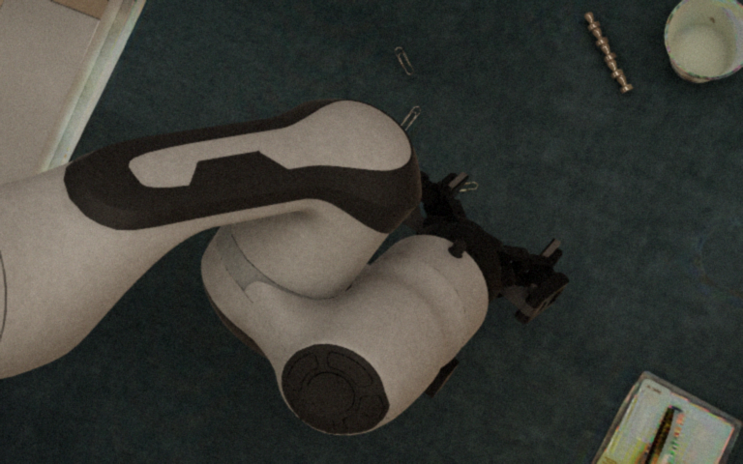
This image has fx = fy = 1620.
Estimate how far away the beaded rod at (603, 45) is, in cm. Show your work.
Actual span ~ 8.4 cm
Opposite edges: (586, 12), (627, 92)
Apparent span = sqrt((627 - 586)**2 + (92 - 12)**2) = 90 px
Distance from the camera = focal length * actual span / apparent span = 1620 * 8.4 / 90 = 151.2 cm
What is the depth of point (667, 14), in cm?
150.5
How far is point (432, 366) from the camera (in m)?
1.079
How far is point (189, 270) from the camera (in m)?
1.521
